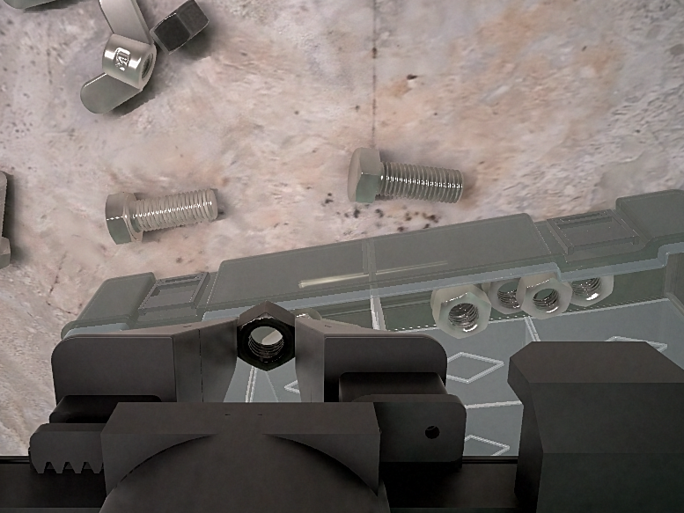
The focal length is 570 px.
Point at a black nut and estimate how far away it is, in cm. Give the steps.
Location: (283, 324)
Edges: (265, 371), (266, 300)
Size in pixels = sqrt((266 - 265)**2 + (371 - 300)**2) = 71 px
Physical size ~ 2.5 cm
Depth = focal length * physical size / size in pixels = 570 * 2.5 / 71 = 20.1 cm
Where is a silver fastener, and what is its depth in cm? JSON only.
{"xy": [116, 82], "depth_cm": 23.9}
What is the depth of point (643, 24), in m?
0.22
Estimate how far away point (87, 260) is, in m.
0.30
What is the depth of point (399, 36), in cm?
23.3
